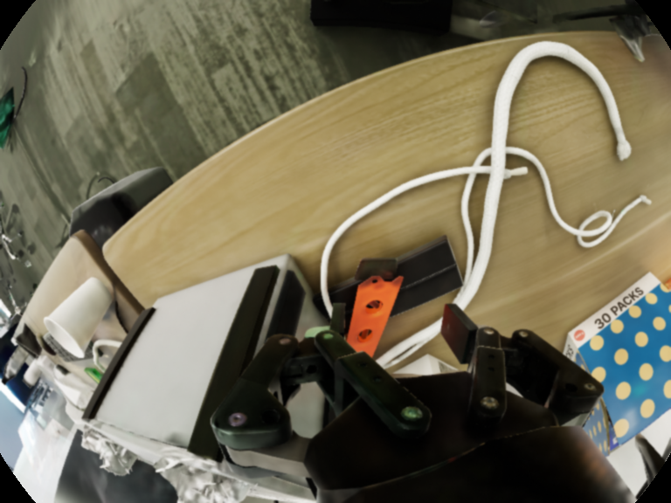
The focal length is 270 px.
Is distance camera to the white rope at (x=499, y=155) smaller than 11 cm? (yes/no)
No
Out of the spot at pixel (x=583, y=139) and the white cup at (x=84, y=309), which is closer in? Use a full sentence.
The spot at pixel (x=583, y=139) and the white cup at (x=84, y=309) differ in depth, and the closer of them is the spot at pixel (x=583, y=139).
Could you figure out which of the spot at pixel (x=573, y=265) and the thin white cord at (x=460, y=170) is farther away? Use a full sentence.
Of the spot at pixel (x=573, y=265) and the thin white cord at (x=460, y=170), the more distant from the viewpoint is the spot at pixel (x=573, y=265).
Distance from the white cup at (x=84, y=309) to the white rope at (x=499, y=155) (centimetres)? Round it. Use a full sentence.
The direct distance between the white rope at (x=499, y=155) and the white cup at (x=84, y=309) works out to 53 cm.
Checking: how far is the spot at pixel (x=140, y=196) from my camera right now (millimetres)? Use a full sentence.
From the lens, the spot at pixel (x=140, y=196) is about 760 mm away.
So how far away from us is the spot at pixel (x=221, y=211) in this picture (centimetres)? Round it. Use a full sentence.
The camera is separated from the spot at pixel (x=221, y=211) by 25 cm.
